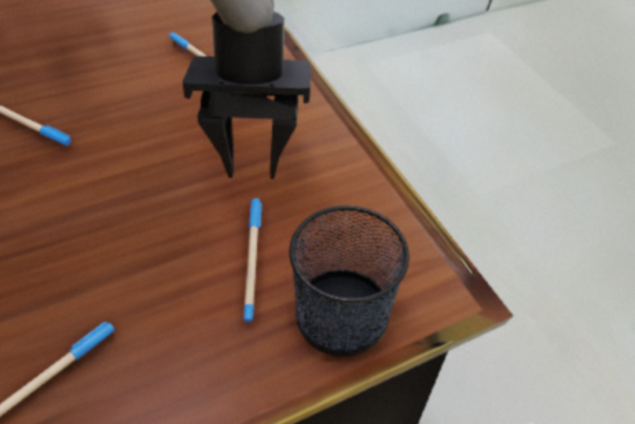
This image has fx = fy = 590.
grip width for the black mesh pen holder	87 millimetres.
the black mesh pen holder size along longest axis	126 millimetres.
